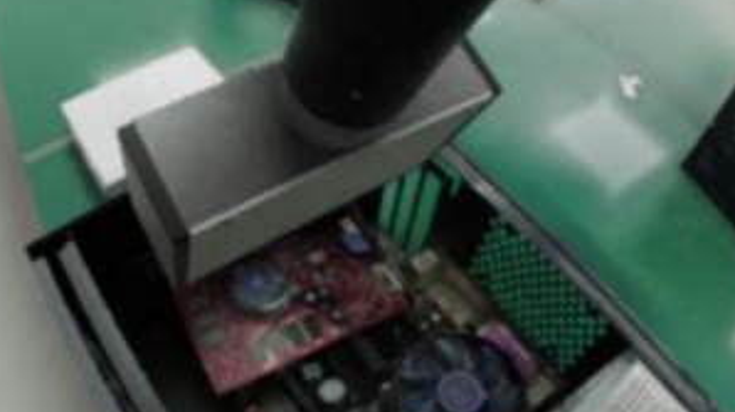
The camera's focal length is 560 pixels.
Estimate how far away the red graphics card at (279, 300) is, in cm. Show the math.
Physical size ≈ 16.8 cm
Opposite edges: (192, 340), (386, 253)
Size in pixels = √((386 − 192)² + (340 − 253)²) = 213 px
Depth = focal length × physical size ÷ size in pixels = 560 × 16.8 ÷ 213 = 44.2 cm
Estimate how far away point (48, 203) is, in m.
0.514
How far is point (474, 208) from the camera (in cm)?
38.4
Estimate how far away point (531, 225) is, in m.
0.337
